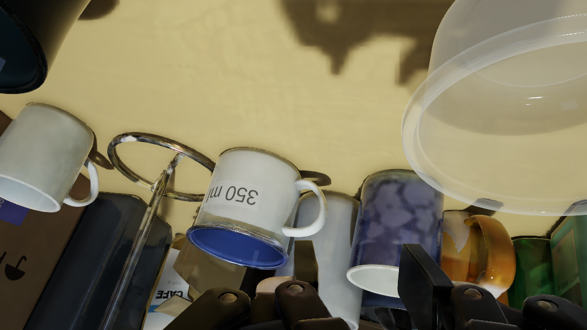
Question: Given 400 millimeters, is point (375, 105) nearer the camera than that? Return a boolean.
Answer: True

Question: What distance separates the white enamel mug @ (244, 217) from the metal paper towel holder @ (116, 302)?
Answer: I get 146 millimeters.

Question: Out of point (99, 14) and the metal paper towel holder @ (116, 302), which one is the farther away?
Answer: Farther: the metal paper towel holder @ (116, 302)

Question: What's the depth of the white enamel mug @ (244, 217) in this frame?
Answer: It's about 365 millimeters away.

Question: Tell me the distance from the camera to point (294, 15).
Answer: Somewhere near 259 millimeters.

